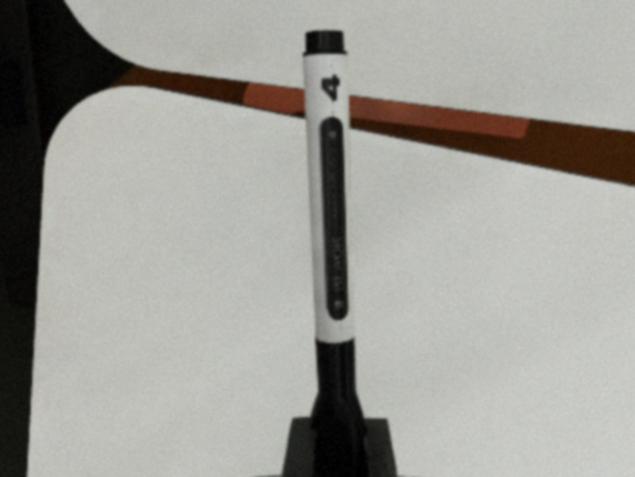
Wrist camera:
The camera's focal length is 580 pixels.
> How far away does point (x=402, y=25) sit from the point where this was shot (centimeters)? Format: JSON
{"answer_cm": 22.1}
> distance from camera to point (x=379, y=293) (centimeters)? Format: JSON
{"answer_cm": 24.9}
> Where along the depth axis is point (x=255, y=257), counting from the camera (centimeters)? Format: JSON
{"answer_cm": 24.8}
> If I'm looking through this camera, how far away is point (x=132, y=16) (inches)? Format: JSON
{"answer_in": 8.9}
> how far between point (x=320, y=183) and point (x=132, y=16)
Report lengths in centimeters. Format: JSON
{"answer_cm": 12.8}
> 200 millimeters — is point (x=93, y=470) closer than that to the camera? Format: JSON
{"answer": false}
